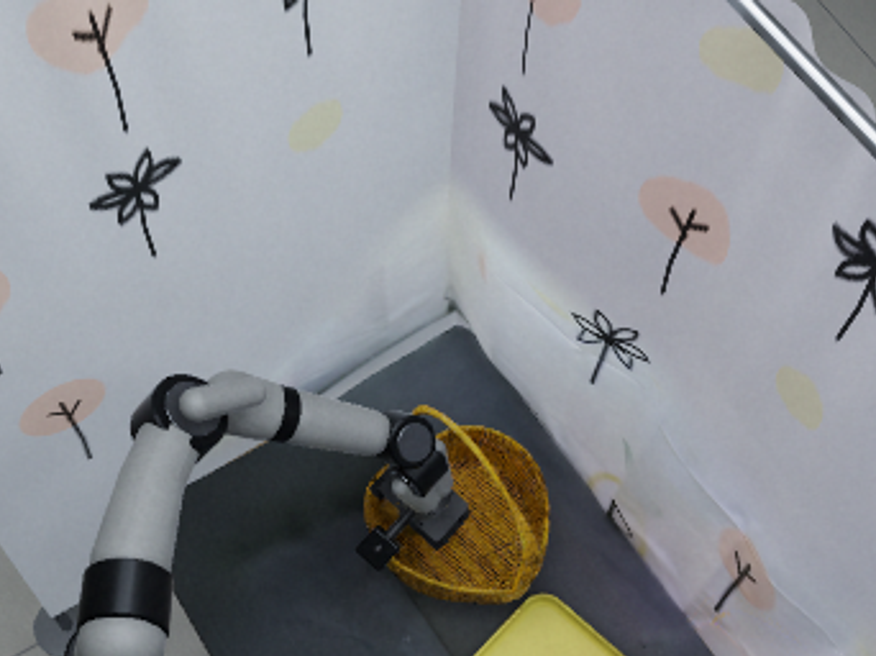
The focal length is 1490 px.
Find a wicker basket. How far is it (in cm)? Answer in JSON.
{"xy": [526, 541], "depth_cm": 184.9}
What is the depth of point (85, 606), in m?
1.425
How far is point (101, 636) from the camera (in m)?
1.401
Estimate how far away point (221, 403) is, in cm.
156.7
